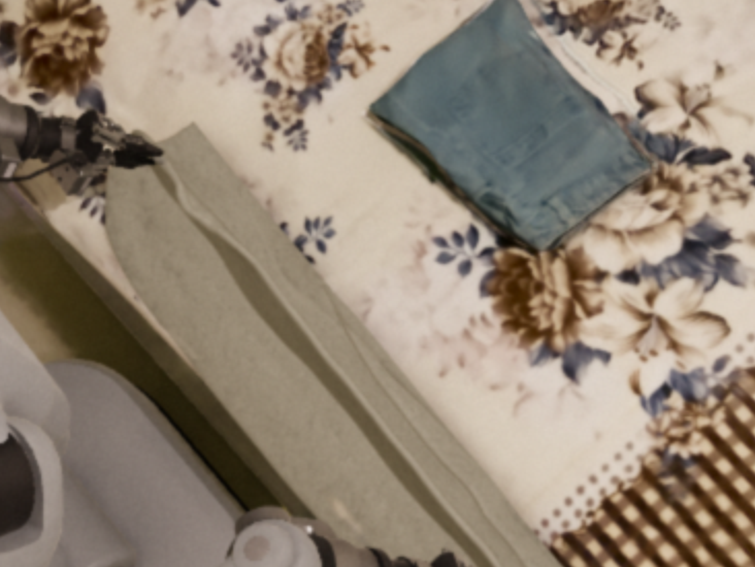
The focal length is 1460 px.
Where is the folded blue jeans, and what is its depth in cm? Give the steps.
Pixel: (465, 95)
Edges: (436, 45), (580, 222)
Size in the image = √((580 - 436)² + (222 - 45)²) = 228 px
True size ≈ 31.8 cm
Depth = focal length · true size / size in the image = 1460 · 31.8 / 228 = 203.6 cm
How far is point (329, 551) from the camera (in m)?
1.473
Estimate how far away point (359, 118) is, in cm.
202.8
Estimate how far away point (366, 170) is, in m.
1.998
